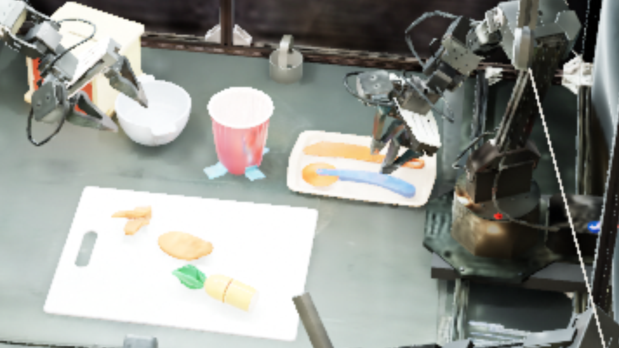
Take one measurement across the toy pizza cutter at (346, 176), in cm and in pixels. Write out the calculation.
True span ≈ 18.0 cm
Opposite edges: (301, 171), (415, 186)
Span in pixels = √((415 - 301)² + (186 - 171)²) = 115 px
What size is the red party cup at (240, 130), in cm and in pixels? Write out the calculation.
True span ≈ 13.5 cm
Opposite edges: (240, 87), (240, 174)
Span in pixels = 174 - 87 = 87 px
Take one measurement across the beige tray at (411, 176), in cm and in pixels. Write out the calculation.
True span ≈ 22.7 cm
Opposite edges: (290, 158), (434, 177)
Span in pixels = √((434 - 290)² + (177 - 158)²) = 145 px
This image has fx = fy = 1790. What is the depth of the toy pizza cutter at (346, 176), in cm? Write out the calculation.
Depth = focal length · true span / span in pixels = 1790 · 18.0 / 115 = 280.2 cm
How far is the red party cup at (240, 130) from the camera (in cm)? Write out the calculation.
Depth = focal length · true span / span in pixels = 1790 · 13.5 / 87 = 277.8 cm
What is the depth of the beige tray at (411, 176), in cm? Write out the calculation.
Depth = focal length · true span / span in pixels = 1790 · 22.7 / 145 = 280.2 cm
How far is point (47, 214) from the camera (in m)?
2.726
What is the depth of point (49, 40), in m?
2.471
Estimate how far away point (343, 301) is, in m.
2.577
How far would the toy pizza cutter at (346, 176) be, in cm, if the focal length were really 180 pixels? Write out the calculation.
Depth = focal length · true span / span in pixels = 180 · 18.0 / 115 = 28.2 cm
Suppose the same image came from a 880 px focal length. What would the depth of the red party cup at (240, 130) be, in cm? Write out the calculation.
Depth = focal length · true span / span in pixels = 880 · 13.5 / 87 = 136.6 cm
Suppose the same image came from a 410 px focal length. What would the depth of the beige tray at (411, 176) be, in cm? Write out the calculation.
Depth = focal length · true span / span in pixels = 410 · 22.7 / 145 = 64.2 cm
